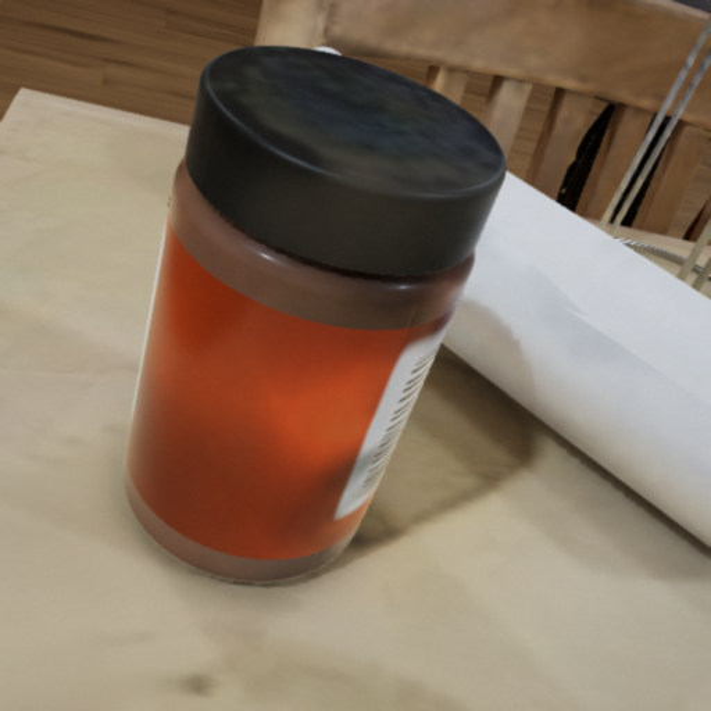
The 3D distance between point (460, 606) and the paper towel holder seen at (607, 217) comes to 0.287 m.
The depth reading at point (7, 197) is 0.352 m.
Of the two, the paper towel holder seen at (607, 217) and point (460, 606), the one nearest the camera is point (460, 606).
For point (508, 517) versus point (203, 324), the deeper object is point (508, 517).
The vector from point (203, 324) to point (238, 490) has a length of 0.047 m.
